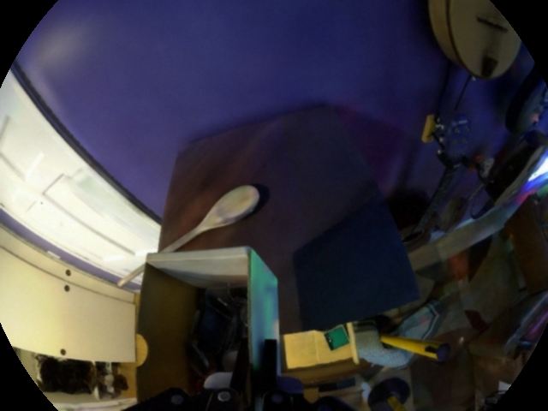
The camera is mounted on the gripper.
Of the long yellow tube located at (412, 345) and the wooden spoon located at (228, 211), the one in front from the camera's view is the wooden spoon.
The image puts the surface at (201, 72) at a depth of 12.9 in.
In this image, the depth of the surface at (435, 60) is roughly 11.9 in.
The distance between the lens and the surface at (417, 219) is 26.1 in.
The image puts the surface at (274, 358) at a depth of 3.2 in.
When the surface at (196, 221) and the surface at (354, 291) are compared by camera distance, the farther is the surface at (196, 221).
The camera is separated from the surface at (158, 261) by 4.6 in.
